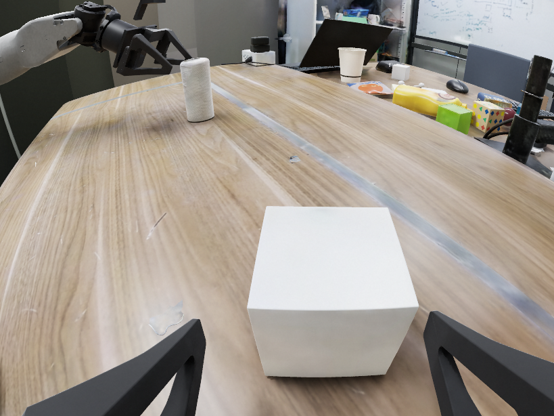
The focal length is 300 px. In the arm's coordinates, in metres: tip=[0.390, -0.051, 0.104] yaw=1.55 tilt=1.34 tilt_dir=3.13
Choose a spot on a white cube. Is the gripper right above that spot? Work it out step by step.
White cube: pixel (314, 283)
Spot straight below the gripper: (312, 384)
Offset right in the picture ≈ 0.001 m
Offset up in the picture ≈ 0.017 m
Picture right, in the arm's axes = (cos(yaw), sin(yaw)) = (cos(1.55), sin(1.55)) = (0.021, 1.000)
Picture up, in the arm's axes = (-sin(yaw), cos(yaw)) = (-1.000, 0.021)
Move = offset right × picture right + offset up × picture up = 0.001 × (0.021, 1.000) + 0.017 × (-1.000, 0.021) = (-0.017, 0.001) m
New position = tip + move = (0.390, -0.051) + (-0.017, 0.001) = (0.373, -0.050) m
Distance to move = √((-0.017)² + 0.001²) = 0.017 m
Lined up (within 0.02 m)? 0.017 < 0.02, so yes
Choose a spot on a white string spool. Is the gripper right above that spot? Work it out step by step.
White string spool: pixel (199, 111)
Spot straight below the gripper: (312, 384)
Offset right in the picture ≈ -0.171 m
Offset up in the picture ≈ 0.402 m
Picture right, in the arm's axes = (cos(yaw), sin(yaw)) = (cos(1.55), sin(1.55)) = (0.021, 1.000)
Picture up, in the arm's axes = (-sin(yaw), cos(yaw)) = (-1.000, 0.021)
Move = offset right × picture right + offset up × picture up = -0.171 × (0.021, 1.000) + 0.402 × (-1.000, 0.021) = (-0.406, -0.163) m
New position = tip + move = (0.390, -0.051) + (-0.406, -0.163) = (-0.016, -0.214) m
Distance to move = √((-0.406)² + (-0.163)²) = 0.437 m
Lined up (within 0.02 m)? 0.437 ≥ 0.02, so no
